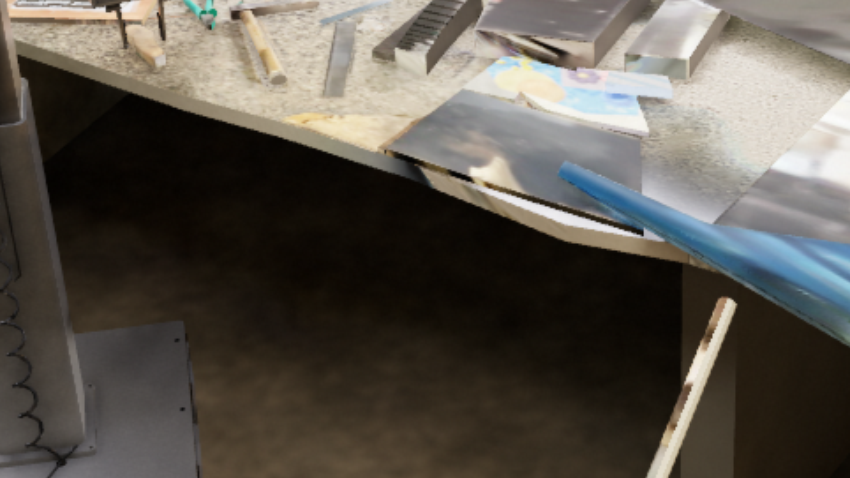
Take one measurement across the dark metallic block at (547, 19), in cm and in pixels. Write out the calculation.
Actual size ≈ 26.6 cm
Edge pixels: (479, 18), (632, 21)
Apparent size = √((632 - 479)² + (21 - 18)²) = 153 px
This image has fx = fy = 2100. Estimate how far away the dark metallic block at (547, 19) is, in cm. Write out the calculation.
Distance from the camera = focal length × actual size / apparent size = 2100 × 26.6 / 153 = 365.1 cm
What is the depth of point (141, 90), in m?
3.577
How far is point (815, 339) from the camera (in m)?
3.675
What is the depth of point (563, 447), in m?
4.070
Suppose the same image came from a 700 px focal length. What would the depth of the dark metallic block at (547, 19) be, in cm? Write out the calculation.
Distance from the camera = focal length × actual size / apparent size = 700 × 26.6 / 153 = 121.7 cm
